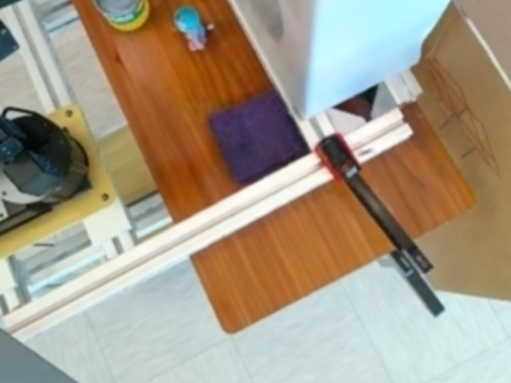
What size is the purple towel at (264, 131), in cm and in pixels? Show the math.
Actual span ≈ 10.3 cm
Endpoints: (222, 153), (291, 118)
Span in pixels = √((291 − 222)² + (153 − 118)²) = 77 px
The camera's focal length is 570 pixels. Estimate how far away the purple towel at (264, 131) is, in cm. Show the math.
Depth = focal length × actual span / span in pixels = 570 × 10.3 / 77 = 76.2 cm
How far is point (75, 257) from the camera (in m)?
0.76
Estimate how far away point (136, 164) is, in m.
1.39
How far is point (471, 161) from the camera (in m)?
0.80
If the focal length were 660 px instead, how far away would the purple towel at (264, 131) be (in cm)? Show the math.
Depth = focal length × actual span / span in pixels = 660 × 10.3 / 77 = 88.3 cm
